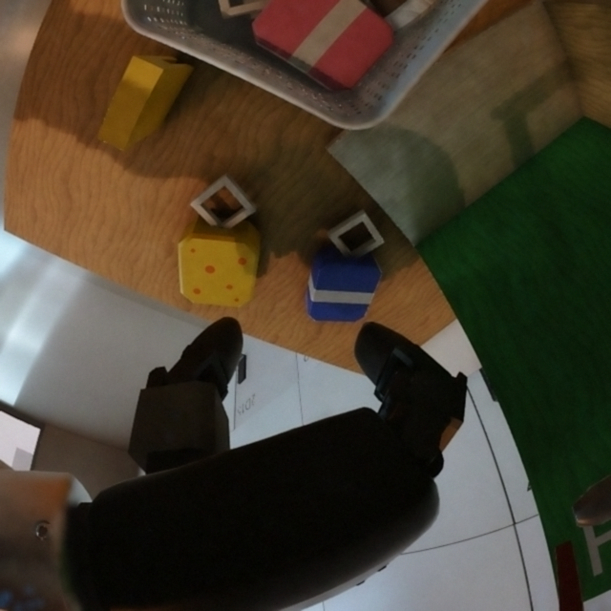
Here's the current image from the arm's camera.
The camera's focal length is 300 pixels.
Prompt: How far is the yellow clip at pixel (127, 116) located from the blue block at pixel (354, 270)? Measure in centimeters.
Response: 14.6

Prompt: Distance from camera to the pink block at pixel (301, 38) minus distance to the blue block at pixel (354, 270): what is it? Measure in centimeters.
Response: -9.4

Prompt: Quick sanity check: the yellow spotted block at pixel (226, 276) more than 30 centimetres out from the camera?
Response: no

